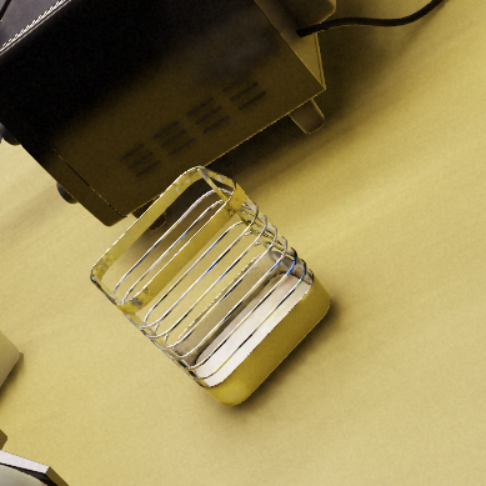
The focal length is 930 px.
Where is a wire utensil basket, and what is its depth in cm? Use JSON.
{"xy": [239, 314], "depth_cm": 61.4}
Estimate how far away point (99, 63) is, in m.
0.706
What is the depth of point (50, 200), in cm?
104.3
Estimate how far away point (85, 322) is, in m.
0.766
